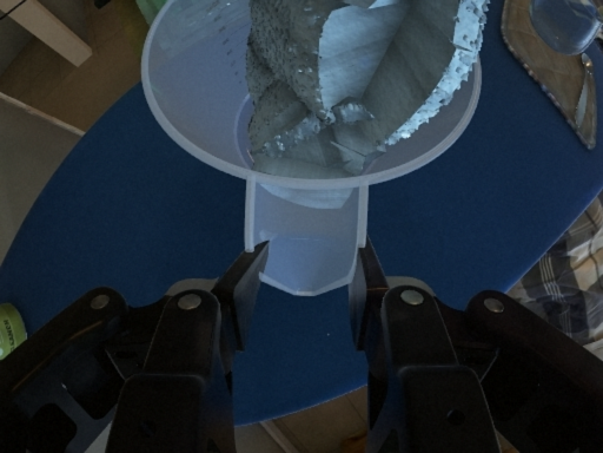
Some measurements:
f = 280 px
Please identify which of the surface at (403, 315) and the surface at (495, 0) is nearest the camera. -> surface at (403, 315)
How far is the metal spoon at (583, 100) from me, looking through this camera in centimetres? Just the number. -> 20.0
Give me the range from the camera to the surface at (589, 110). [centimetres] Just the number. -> 20.9
